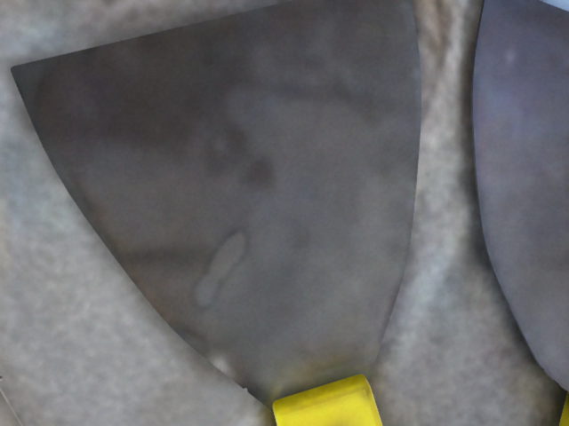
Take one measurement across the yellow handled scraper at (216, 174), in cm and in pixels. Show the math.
Actual size ≈ 8.6 cm
Edges: (216, 18), (216, 367)
Size in the image = 367 - 18 = 349 px
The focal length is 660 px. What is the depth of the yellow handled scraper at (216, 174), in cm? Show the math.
Depth = focal length * actual size / size in the image = 660 * 8.6 / 349 = 16.3 cm
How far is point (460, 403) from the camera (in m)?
0.187
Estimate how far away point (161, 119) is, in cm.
15.9
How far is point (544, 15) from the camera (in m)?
0.174
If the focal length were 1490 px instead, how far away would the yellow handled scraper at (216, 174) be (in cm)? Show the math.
Depth = focal length * actual size / size in the image = 1490 * 8.6 / 349 = 36.7 cm
